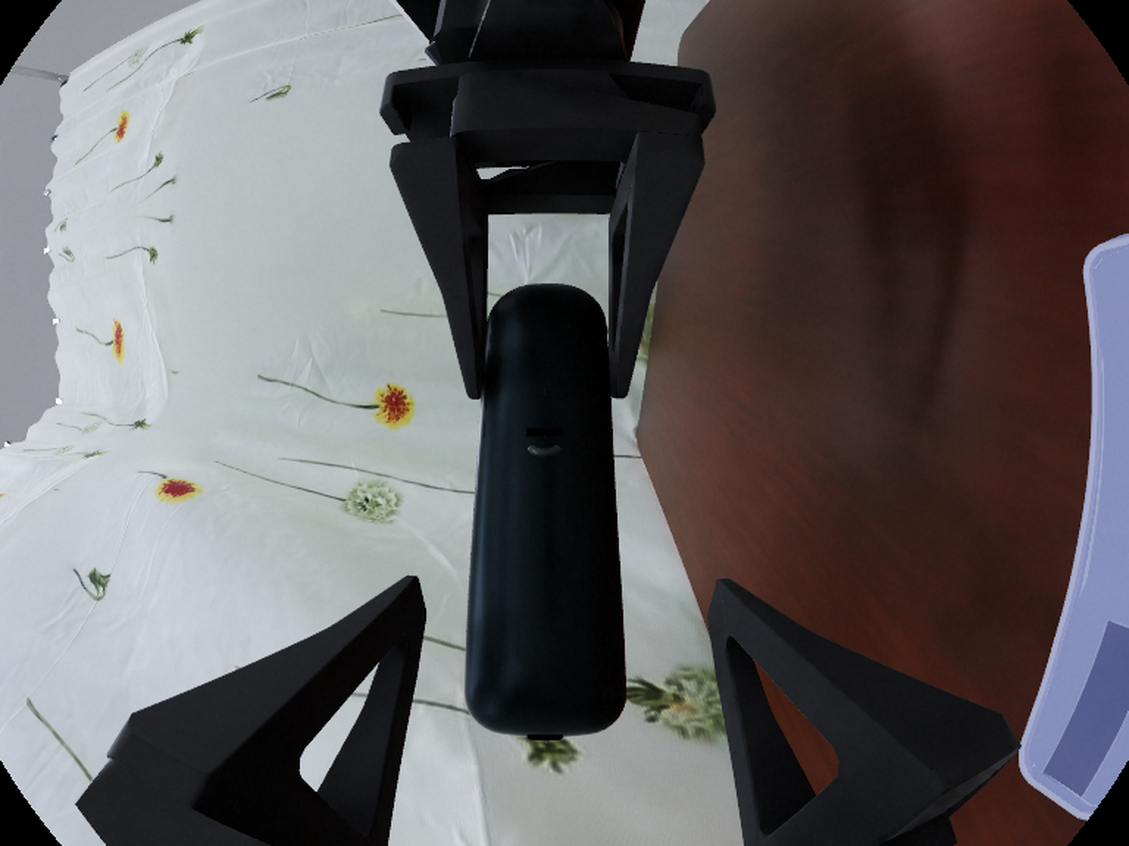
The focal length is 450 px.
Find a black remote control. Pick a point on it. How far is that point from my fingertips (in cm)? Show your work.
Where the fingertips would meet: pixel (568, 601), depth ≈ 10.4 cm
Black remote control: pixel (563, 463), depth ≈ 12.5 cm
Ahead = object depth − fingertip depth = 12.5 − 10.4 = 2.1 cm
Right of the fingertips ≈ -0.1 cm
Down from the fingertips ≈ -3.2 cm
Straight-line distance = √(ahead² + right² + down²) = √(2.1² + (-0.1)² + (-3.2)²) = 3.8 cm
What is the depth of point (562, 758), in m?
0.214
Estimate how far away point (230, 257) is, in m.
0.530
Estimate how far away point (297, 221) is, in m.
0.525
